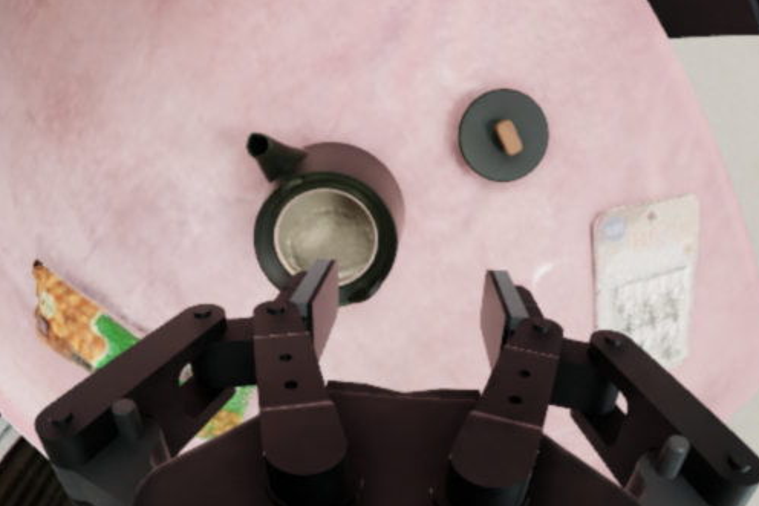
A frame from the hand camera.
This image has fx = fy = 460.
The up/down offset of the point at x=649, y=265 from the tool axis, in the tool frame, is 5.9 cm down.
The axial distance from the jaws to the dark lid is 14.8 cm.
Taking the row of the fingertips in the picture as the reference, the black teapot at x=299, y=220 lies above it.
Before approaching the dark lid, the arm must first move 4.4 cm right and 4.5 cm up.
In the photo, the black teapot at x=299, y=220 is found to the left of the gripper.
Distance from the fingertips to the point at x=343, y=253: 16.0 cm.
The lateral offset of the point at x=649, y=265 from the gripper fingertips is 18.8 cm right.
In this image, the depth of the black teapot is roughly 29.7 cm.
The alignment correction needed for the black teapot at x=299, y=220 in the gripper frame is 7.8 cm left and 1.5 cm down.
